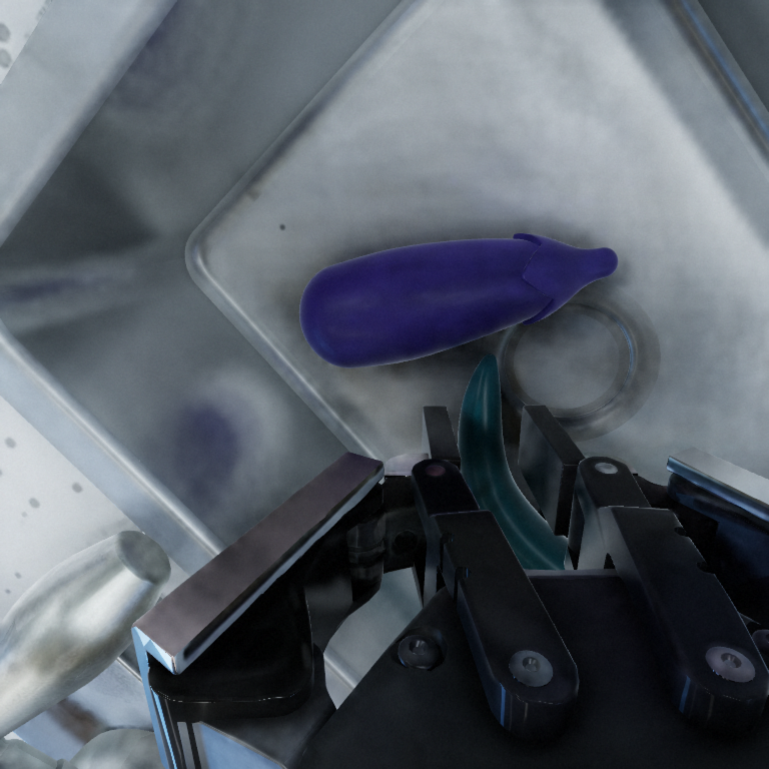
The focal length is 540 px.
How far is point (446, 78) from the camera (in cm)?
14.3
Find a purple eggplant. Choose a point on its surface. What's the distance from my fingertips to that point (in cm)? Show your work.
Where the fingertips would meet: at (482, 428), depth ≈ 16.8 cm
Purple eggplant: at (482, 274), depth ≈ 13.6 cm
Forward = object depth - fingertip depth = 13.6 - 16.8 = -3.2 cm
Right of the fingertips ≈ -0.6 cm
Down from the fingertips ≈ -4.1 cm
Straight-line distance = √(forward² + right² + down²) = √((-3.2)² + (-0.6)² + (-4.1)²) = 5.2 cm
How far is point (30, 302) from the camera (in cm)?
12.2
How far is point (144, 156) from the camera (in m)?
0.116
